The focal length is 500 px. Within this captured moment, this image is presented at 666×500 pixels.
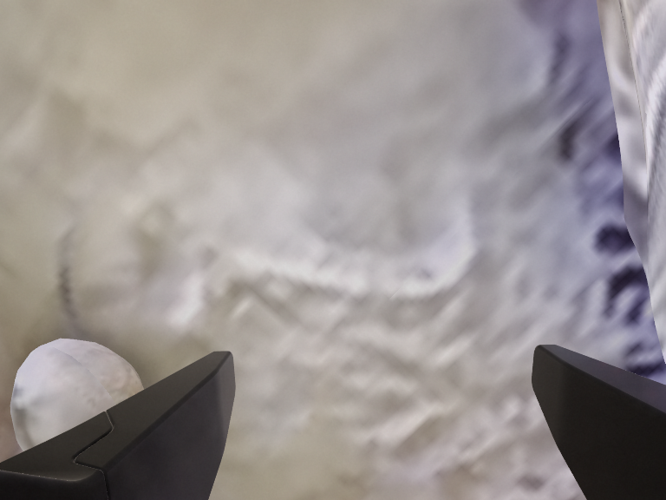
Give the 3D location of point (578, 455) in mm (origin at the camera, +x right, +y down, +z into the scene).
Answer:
(46, 38, 92)

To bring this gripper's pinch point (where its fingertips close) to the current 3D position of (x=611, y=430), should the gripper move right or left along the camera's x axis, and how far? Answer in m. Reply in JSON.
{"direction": "right", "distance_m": 0.035}

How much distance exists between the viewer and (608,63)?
11.6 cm

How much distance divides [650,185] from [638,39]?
0.119 feet

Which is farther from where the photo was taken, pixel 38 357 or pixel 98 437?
pixel 38 357

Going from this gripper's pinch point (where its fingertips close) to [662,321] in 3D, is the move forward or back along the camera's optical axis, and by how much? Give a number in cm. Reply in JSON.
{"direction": "forward", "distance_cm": 2.5}

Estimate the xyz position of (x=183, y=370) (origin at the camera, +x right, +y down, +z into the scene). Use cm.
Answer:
(-2.9, 2.3, 9.6)

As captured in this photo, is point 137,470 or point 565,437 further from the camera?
point 565,437

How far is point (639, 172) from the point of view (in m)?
0.118

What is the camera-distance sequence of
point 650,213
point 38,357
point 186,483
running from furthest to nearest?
point 38,357 > point 650,213 > point 186,483

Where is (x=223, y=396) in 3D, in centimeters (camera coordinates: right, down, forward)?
(-2.2, 2.9, 10.0)

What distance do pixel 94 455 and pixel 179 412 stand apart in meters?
0.018

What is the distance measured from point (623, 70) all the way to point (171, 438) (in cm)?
11.8

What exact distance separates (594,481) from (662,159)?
9.0 cm

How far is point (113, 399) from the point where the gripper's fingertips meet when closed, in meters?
0.112

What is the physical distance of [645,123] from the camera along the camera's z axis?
123mm

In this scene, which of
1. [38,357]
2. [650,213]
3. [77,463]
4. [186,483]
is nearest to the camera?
[77,463]

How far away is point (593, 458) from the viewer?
0.088 meters

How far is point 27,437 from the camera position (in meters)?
0.172

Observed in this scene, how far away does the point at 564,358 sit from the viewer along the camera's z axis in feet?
0.322

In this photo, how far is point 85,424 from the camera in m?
0.072

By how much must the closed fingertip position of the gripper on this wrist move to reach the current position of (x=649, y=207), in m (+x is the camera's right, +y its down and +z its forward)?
(0.067, -0.038, 0.011)

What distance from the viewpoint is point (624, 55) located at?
0.108 m

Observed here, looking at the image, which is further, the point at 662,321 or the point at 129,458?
the point at 662,321

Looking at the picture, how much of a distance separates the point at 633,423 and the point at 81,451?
0.264ft

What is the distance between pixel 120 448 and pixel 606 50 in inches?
4.99

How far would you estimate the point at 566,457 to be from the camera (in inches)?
3.78
